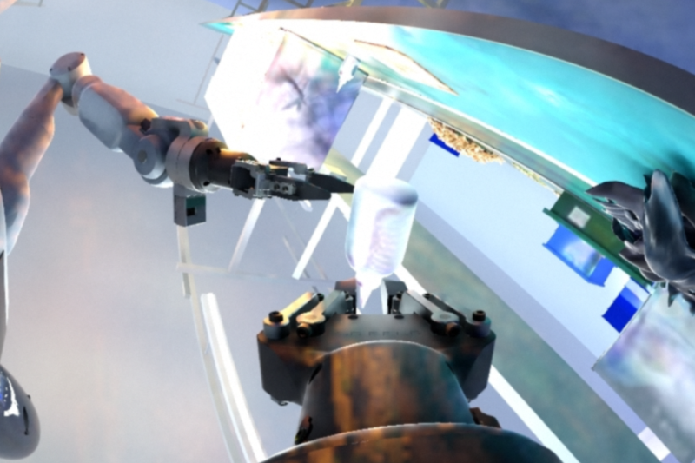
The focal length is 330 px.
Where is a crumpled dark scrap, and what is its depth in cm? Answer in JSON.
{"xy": [665, 241], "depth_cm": 16.8}
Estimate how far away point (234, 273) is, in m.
1.71
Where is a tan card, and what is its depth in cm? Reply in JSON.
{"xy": [400, 63], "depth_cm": 51.2}
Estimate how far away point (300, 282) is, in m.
1.99
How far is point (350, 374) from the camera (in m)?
0.07
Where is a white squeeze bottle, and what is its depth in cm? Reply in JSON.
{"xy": [373, 214], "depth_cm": 18.2}
